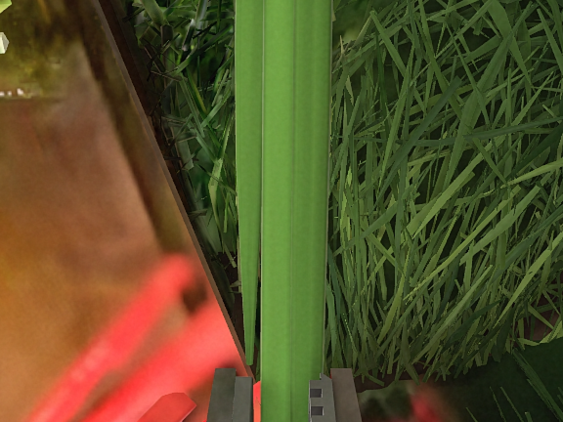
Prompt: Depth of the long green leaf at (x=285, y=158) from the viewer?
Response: 112 millimeters

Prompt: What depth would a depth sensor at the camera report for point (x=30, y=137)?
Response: 255 millimeters

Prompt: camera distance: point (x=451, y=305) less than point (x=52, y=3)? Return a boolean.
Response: false

